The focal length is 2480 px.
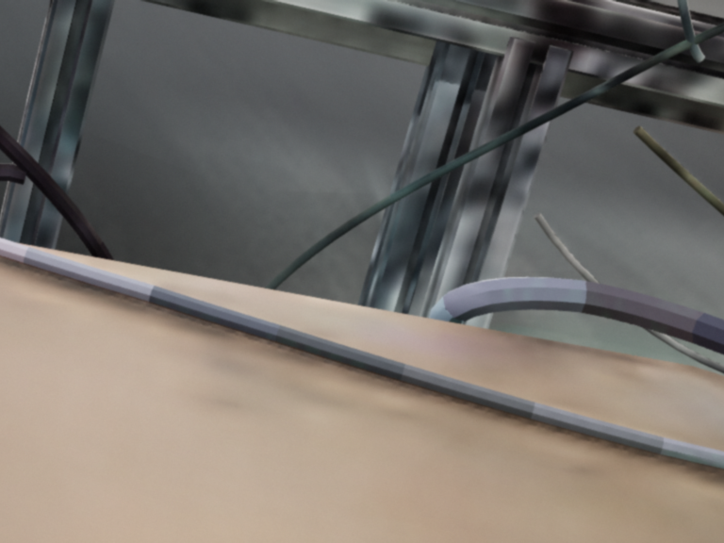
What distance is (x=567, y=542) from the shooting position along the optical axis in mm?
603

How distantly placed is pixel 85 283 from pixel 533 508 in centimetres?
14.2

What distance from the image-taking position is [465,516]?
23.69 inches

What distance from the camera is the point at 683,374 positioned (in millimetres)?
736

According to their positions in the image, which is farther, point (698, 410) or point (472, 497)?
point (698, 410)

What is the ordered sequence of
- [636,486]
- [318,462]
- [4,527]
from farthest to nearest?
[636,486] → [318,462] → [4,527]

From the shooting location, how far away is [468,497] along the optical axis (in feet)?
2.01

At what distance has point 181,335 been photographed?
0.66 metres

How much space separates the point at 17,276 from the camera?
0.67 metres

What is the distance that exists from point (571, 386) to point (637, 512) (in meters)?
0.08

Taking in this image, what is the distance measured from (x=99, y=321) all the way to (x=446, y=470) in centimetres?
10.2

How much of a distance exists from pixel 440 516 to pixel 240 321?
0.10m

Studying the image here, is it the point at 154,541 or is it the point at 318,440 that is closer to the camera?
the point at 154,541

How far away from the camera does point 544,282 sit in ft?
2.41

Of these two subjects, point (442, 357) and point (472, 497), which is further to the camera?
point (442, 357)

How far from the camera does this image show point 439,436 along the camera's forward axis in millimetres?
643

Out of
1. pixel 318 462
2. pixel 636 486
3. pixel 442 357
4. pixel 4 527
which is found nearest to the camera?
pixel 4 527

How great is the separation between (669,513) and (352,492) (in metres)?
0.09

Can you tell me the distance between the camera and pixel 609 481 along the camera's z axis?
0.65m

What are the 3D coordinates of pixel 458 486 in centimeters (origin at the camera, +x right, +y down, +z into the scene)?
(2.4, 5.3, 61.7)

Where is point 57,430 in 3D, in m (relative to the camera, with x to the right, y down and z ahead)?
(-0.072, 0.038, 0.585)

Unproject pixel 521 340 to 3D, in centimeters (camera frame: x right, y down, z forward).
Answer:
(4.7, 2.0, 72.6)
